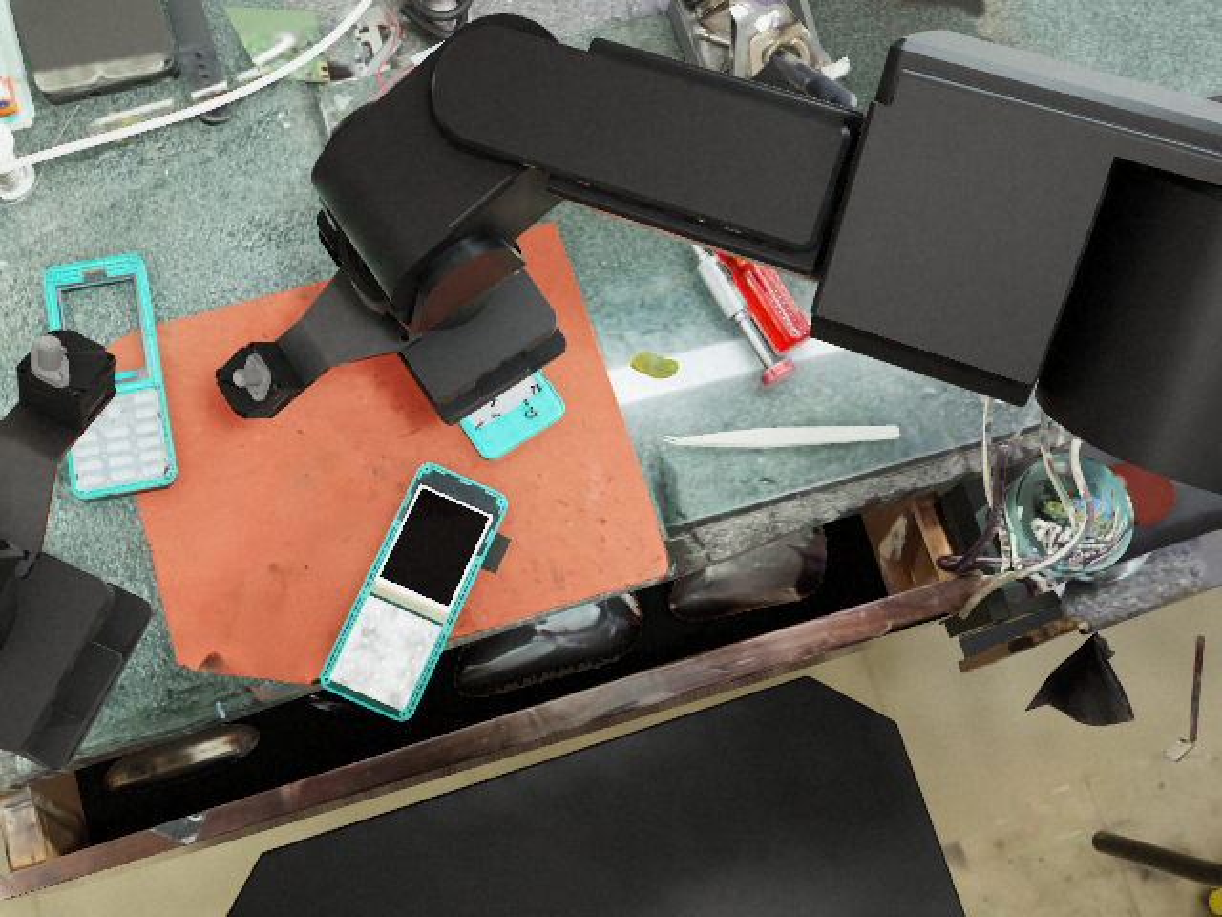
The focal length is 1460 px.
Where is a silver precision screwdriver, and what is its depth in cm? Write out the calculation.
Pixel: (709, 268)
Endpoints: (697, 261), (783, 380)
Apparent span = √((783 − 697)² + (380 − 261)²) = 147 px
Actual span ≈ 7.9 cm
Depth = focal length × actual span ÷ apparent span = 1460 × 7.9 ÷ 147 = 78.5 cm
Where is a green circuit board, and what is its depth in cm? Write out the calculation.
Pixel: (254, 25)
Endpoints: (242, 42), (299, 9)
Apparent span = √((299 − 242)² + (42 − 9)²) = 66 px
Actual span ≈ 3.7 cm
Depth = focal length × actual span ÷ apparent span = 1460 × 3.7 ÷ 66 = 81.8 cm
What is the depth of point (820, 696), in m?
1.270
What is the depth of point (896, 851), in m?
1.245
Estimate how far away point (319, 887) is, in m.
1.190
